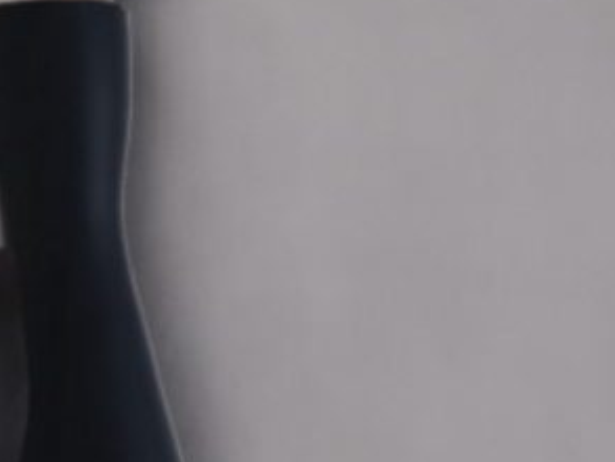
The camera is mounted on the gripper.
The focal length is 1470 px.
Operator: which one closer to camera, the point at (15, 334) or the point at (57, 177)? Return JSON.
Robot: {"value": "point at (15, 334)"}
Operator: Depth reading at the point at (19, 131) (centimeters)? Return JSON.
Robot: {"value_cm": 18.2}
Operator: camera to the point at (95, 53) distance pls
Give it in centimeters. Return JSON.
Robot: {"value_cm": 18.4}
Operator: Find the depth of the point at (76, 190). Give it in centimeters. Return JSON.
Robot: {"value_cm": 18.4}
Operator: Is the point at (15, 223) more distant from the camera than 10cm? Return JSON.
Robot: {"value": true}
